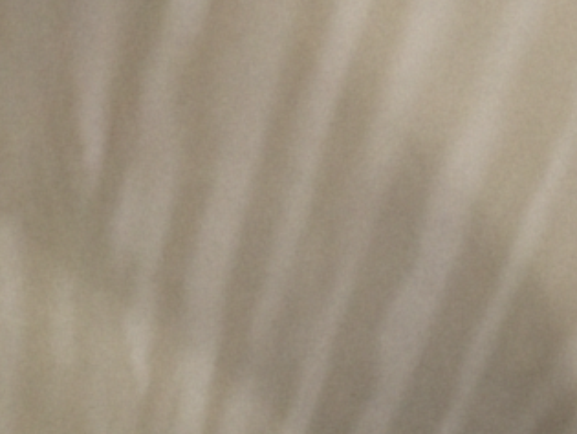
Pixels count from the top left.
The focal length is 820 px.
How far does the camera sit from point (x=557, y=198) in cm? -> roughly 6.7 cm
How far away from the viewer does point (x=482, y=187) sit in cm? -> roughly 6.7 cm
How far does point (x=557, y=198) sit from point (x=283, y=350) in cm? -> roughly 2.8 cm
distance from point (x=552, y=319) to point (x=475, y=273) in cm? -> roughly 0.9 cm
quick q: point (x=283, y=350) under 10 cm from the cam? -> yes
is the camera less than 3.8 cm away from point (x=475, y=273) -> no
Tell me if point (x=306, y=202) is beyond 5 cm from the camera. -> yes
